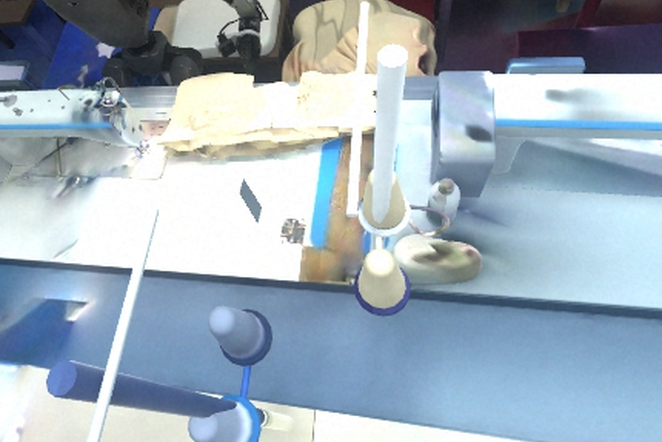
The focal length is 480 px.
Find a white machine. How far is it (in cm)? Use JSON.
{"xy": [26, 125], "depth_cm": 111.2}
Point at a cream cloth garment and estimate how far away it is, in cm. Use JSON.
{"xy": [250, 130], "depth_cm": 110.2}
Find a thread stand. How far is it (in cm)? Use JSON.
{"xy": [382, 194], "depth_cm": 60.6}
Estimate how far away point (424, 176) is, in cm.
103.7
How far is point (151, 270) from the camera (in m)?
1.09
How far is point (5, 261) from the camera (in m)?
1.22
